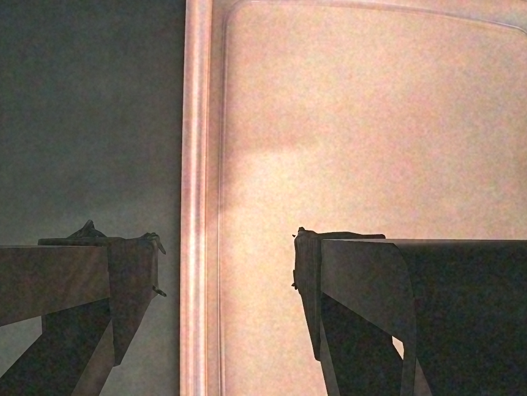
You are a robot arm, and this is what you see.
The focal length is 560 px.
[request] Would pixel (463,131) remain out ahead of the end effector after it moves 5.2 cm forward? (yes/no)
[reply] yes
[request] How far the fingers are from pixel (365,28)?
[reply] 11.4 cm
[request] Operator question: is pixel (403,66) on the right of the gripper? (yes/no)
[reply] yes
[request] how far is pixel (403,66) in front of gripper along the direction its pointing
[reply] 9.1 cm
